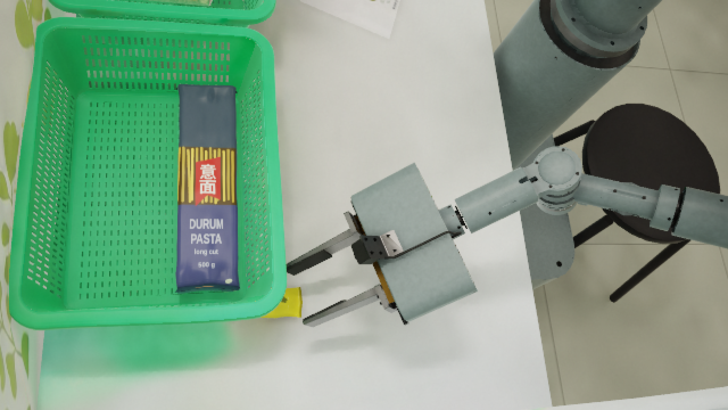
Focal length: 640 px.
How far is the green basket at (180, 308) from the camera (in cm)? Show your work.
Actual span ≈ 26.7 cm
Opposite edges: (18, 173), (280, 173)
Span in the image = 280 − 18 = 262 px
Distance from the camera = focal length × actual span ÷ span in the image = 640 × 26.7 ÷ 262 = 65.2 cm
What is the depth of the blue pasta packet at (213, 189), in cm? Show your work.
Actual span ≈ 6.8 cm
Opposite edges: (177, 189), (236, 189)
Span in the image = 236 − 177 = 59 px
Distance from the camera = focal length × actual span ÷ span in the image = 640 × 6.8 ÷ 59 = 73.8 cm
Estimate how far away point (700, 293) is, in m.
1.819
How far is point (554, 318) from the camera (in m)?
1.681
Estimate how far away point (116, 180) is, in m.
0.775
